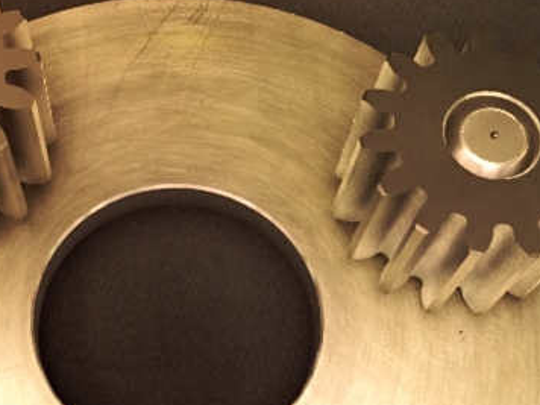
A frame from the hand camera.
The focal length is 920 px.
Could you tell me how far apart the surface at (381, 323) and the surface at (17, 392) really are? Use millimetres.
64
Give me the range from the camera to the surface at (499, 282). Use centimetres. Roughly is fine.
15
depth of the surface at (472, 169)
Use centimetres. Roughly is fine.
15
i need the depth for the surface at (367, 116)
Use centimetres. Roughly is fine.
15
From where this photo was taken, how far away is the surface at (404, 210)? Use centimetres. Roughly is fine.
15
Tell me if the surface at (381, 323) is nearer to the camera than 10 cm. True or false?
False.
